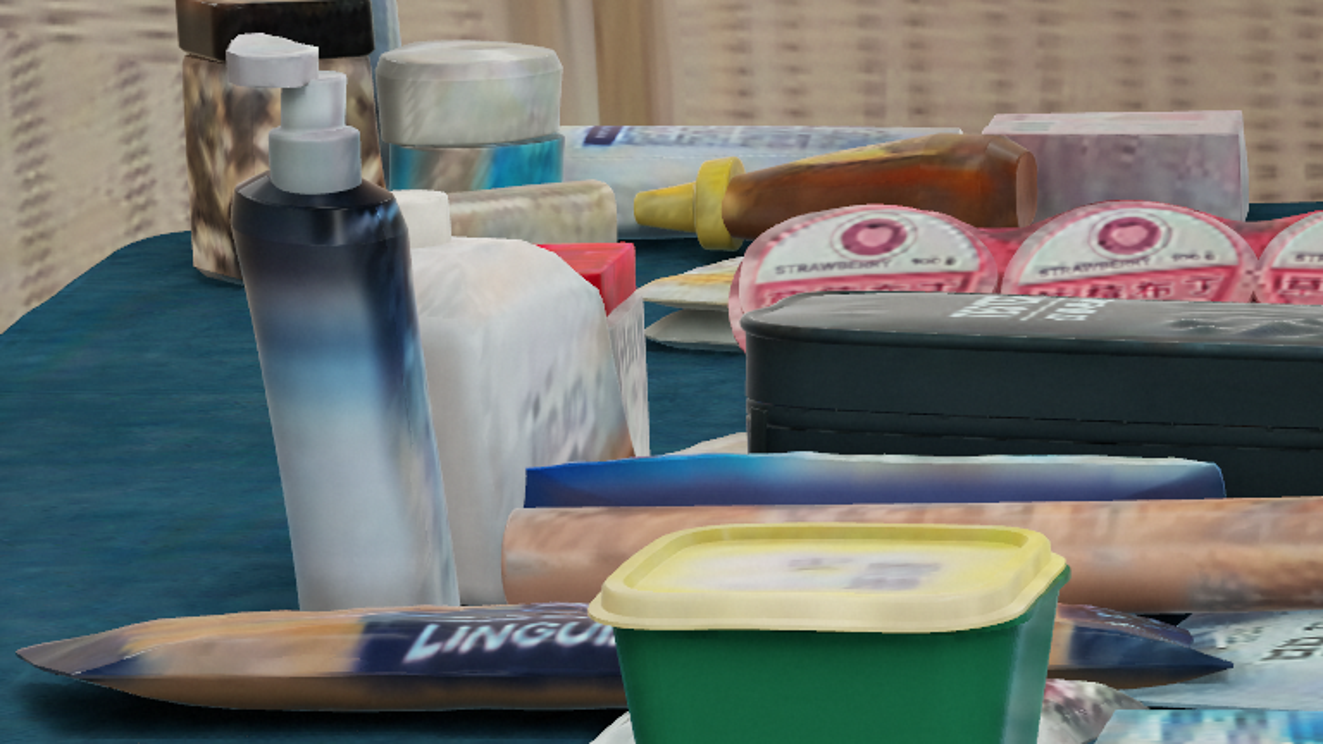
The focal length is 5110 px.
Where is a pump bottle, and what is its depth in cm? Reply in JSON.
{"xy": [355, 365], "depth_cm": 122.9}
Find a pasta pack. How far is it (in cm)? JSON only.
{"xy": [245, 674], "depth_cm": 116.6}
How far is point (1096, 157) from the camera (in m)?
1.942
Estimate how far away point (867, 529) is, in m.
1.089
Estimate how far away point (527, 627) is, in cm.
116.6
